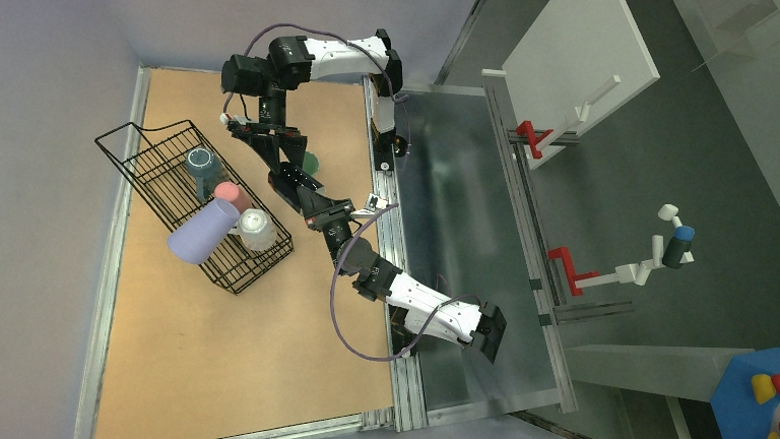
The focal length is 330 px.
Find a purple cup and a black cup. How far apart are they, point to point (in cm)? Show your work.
Purple cup: at (191, 236), depth ≈ 65.5 cm
Black cup: at (290, 196), depth ≈ 69.8 cm
Gap in the image plane ≈ 20.3 cm
Depth gap = 69.8 - 65.5 = 4.3 cm
Total distance = √(gap in the image plane² + depth gap²) = √(20.3² + 4.3²) = 20.8 cm
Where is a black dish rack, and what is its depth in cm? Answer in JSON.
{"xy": [198, 207], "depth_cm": 83.2}
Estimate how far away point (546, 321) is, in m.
1.11
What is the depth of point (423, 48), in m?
1.18
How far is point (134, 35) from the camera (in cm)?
100.7
